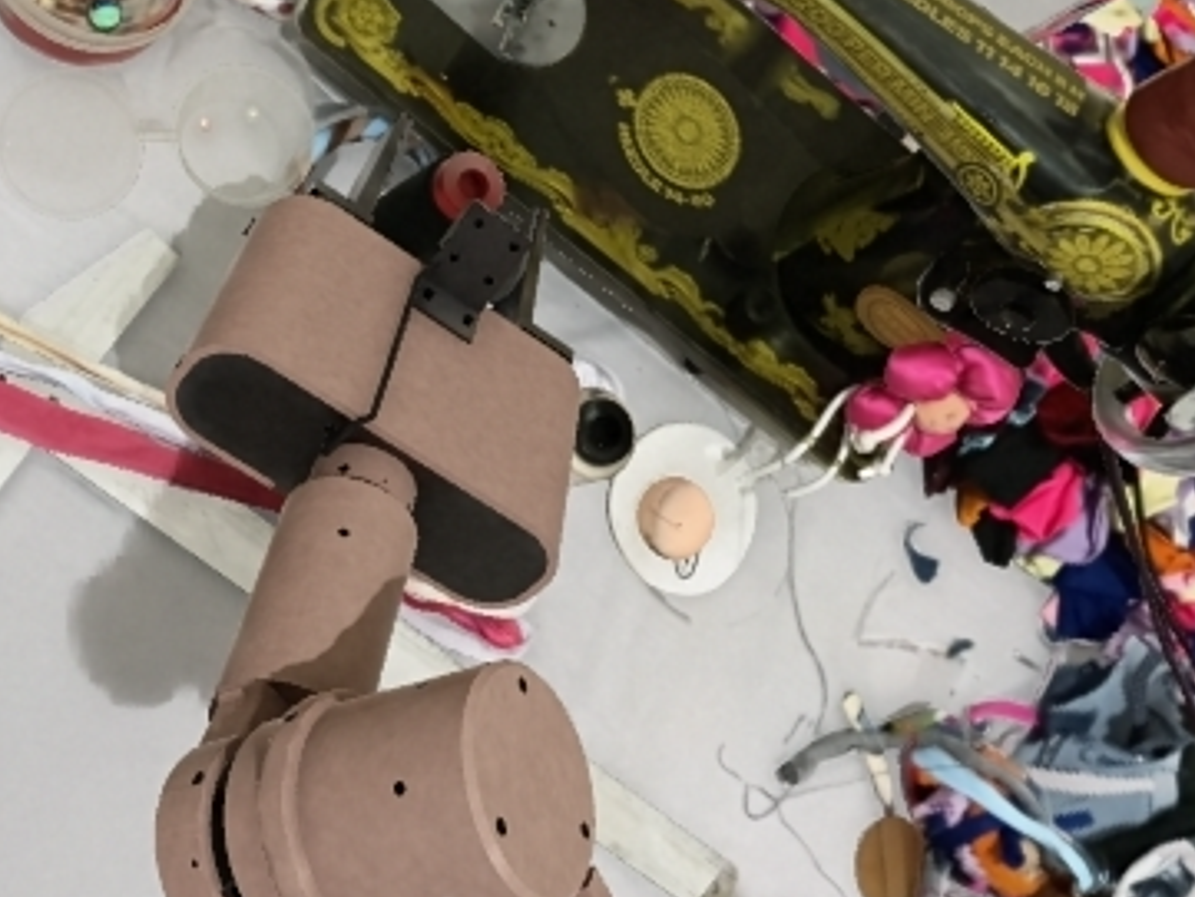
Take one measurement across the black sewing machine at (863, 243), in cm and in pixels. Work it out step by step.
Physical span: about 22.6 cm
Edge pixels: (737, 400), (1029, 39)
Span in the image = sqrt((1029 - 737)^2 + (400 - 39)^2) = 464 px
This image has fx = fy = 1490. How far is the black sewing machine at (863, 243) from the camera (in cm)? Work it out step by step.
Depth = focal length * physical span / span in the image = 1490 * 22.6 / 464 = 72.6 cm
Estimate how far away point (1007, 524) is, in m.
0.868
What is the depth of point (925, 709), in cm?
82.4
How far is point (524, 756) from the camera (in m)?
0.362
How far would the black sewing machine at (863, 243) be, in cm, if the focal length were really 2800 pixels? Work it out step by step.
Depth = focal length * physical span / span in the image = 2800 * 22.6 / 464 = 136.4 cm
